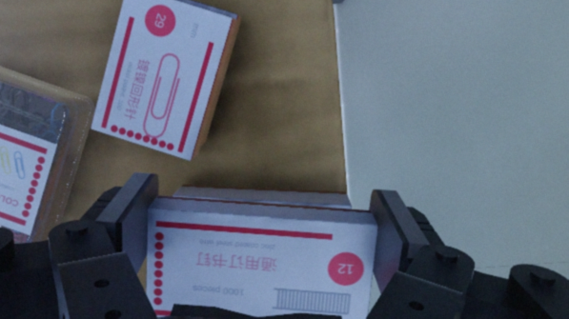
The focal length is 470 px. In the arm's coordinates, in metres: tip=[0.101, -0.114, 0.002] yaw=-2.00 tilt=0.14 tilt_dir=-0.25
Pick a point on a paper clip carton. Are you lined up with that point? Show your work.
Paper clip carton: pixel (156, 29)
Going straight down, the gripper lands at: (267, 177)
Gap right in the picture ≈ -0.041 m
Gap up in the picture ≈ 0.056 m
Picture right, in the arm's axes = (cos(yaw), sin(yaw)) = (cos(-2.00), sin(-2.00)) = (-0.416, -0.909)
Picture up, in the arm's axes = (-sin(yaw), cos(yaw)) = (0.909, -0.416)
Move = gap right × picture right + gap up × picture up = -0.041 × (-0.416, -0.909) + 0.056 × (0.909, -0.416) = (0.068, 0.014) m
New position = tip + move = (0.101, -0.114) + (0.068, 0.014) = (0.169, -0.100) m
Length of the move = √(0.068² + 0.014²) = 0.069 m
Lined up (within 0.02 m)? 0.069 ≥ 0.02, so no
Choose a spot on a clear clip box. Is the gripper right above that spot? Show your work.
Clear clip box: pixel (59, 201)
Going straight down, the gripper lands at: (267, 177)
Gap right in the picture ≈ -0.082 m
Gap up in the picture ≈ -0.013 m
Picture right, in the arm's axes = (cos(yaw), sin(yaw)) = (cos(-2.00), sin(-2.00)) = (-0.416, -0.909)
Picture up, in the arm's axes = (-sin(yaw), cos(yaw)) = (0.909, -0.416)
Move = gap right × picture right + gap up × picture up = -0.082 × (-0.416, -0.909) + (-0.013) × (0.909, -0.416) = (0.022, 0.080) m
New position = tip + move = (0.101, -0.114) + (0.022, 0.080) = (0.123, -0.034) m
Length of the move = √(0.022² + 0.080²) = 0.083 m
Lined up (within 0.02 m)? 0.083 ≥ 0.02, so no
